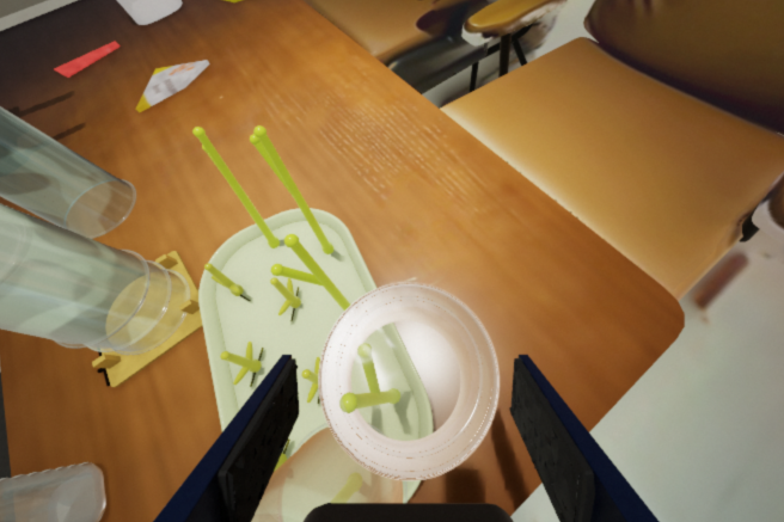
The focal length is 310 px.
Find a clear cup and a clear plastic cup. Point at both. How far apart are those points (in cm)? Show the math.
Clear cup: pixel (68, 178), depth ≈ 35.5 cm
Clear plastic cup: pixel (14, 281), depth ≈ 21.1 cm
Difference in the image plane ≈ 15.0 cm
Depth difference = 35.5 − 21.1 = 14.4 cm
Straight-line distance = √(difference in the image plane² + depth difference²) = √(15.0² + 14.4²) = 20.8 cm
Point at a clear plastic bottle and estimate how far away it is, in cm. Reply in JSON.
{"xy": [25, 508], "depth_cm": 22.4}
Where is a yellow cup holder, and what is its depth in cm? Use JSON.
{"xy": [123, 372], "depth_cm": 32.1}
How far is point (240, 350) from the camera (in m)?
0.303
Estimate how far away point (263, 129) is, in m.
0.187
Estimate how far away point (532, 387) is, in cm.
10.8
